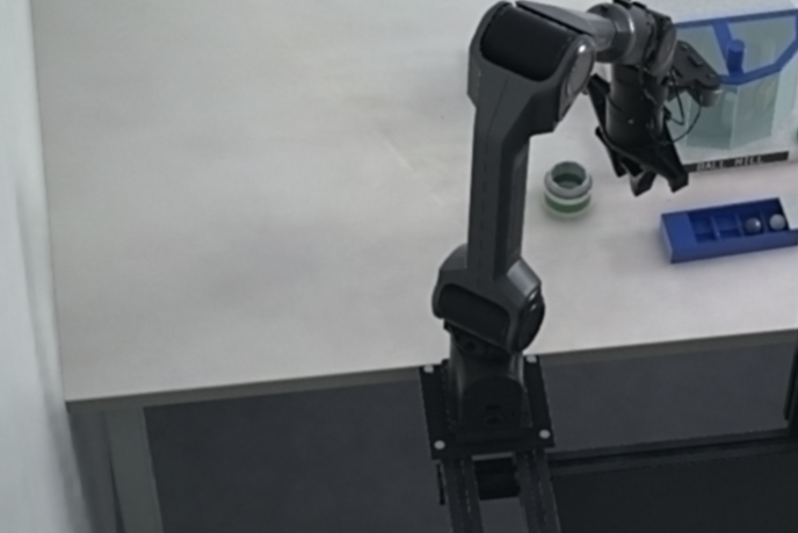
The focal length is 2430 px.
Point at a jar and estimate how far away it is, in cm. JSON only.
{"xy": [558, 196], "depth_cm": 257.9}
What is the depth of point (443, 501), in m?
2.414
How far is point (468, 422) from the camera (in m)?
2.349
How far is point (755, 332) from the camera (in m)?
2.524
